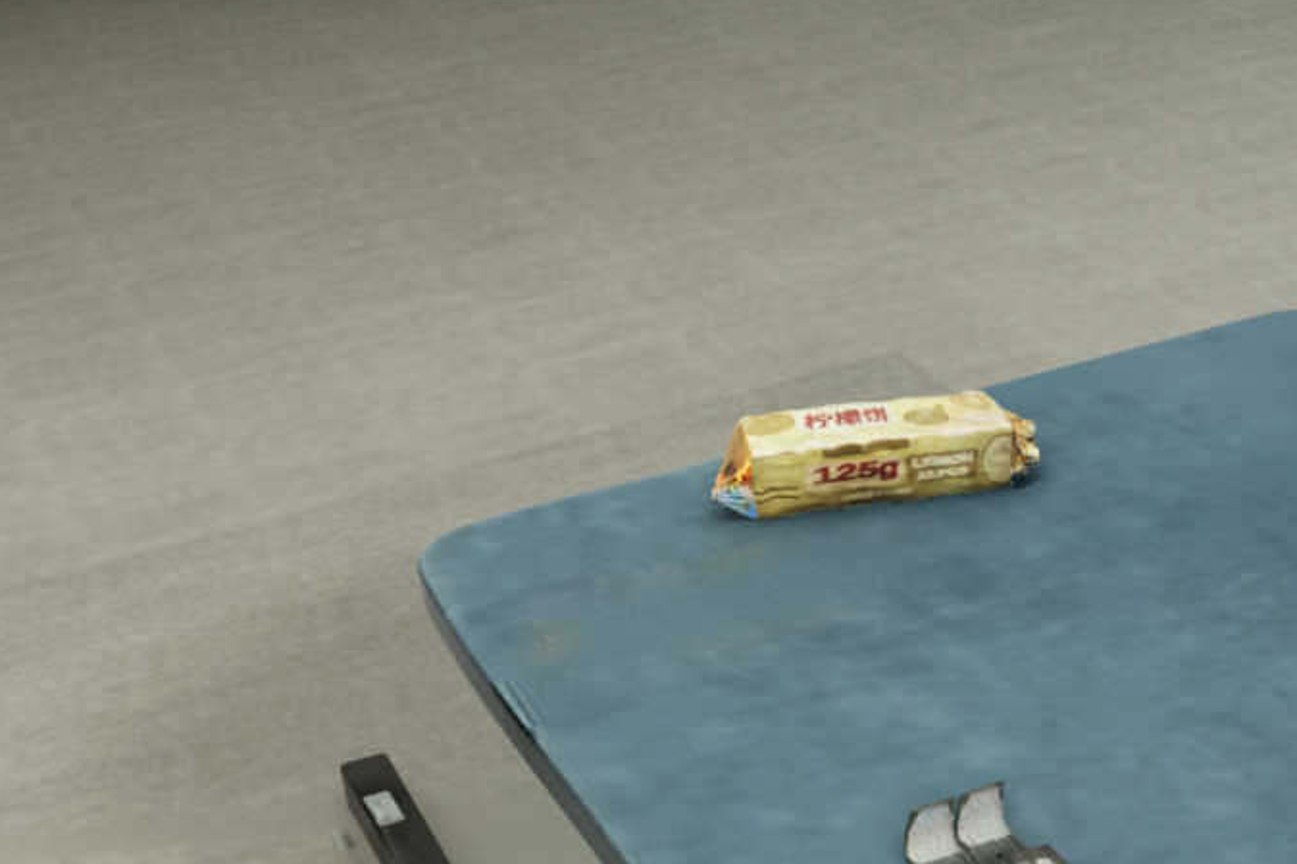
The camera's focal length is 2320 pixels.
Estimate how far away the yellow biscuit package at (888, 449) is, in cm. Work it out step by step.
Physical size ≈ 21.4 cm
Endpoints: (720, 471), (1033, 432)
Apparent size = √((1033 − 720)² + (471 − 432)²) = 315 px
Depth = focal length × physical size / apparent size = 2320 × 21.4 / 315 = 157.6 cm
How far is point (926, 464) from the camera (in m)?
1.514
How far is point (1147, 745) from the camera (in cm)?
127.4
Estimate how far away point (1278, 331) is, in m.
1.728
